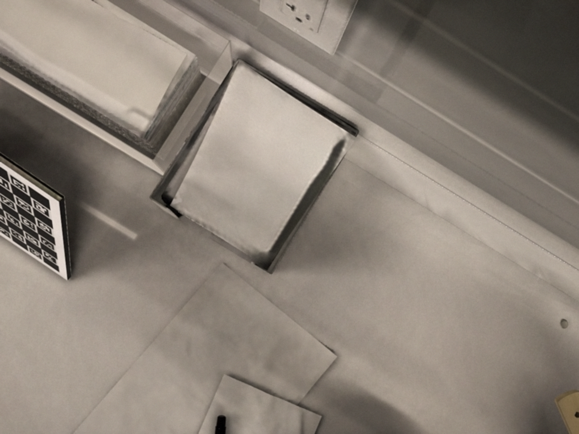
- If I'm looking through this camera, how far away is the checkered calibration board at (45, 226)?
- 490 mm
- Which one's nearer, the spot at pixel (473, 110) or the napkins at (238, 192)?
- the spot at pixel (473, 110)
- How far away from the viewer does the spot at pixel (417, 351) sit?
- 630 mm
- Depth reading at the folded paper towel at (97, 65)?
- 491 mm
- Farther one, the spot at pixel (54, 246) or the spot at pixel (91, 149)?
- the spot at pixel (91, 149)
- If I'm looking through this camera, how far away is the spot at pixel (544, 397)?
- 639 mm
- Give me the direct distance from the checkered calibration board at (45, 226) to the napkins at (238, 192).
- 182 mm
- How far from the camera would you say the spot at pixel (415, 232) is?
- 640 mm
